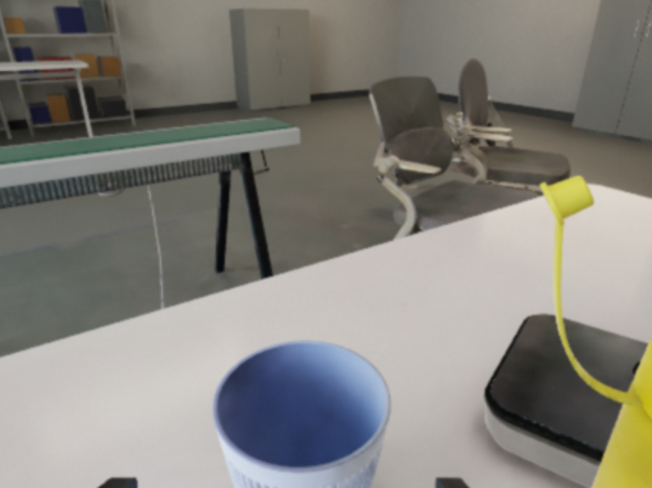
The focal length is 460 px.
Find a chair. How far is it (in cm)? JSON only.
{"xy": [405, 148], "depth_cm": 153.3}
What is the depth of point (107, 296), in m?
1.90
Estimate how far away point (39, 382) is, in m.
0.38
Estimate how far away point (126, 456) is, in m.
0.31
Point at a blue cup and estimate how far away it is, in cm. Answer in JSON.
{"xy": [306, 438], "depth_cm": 27.0}
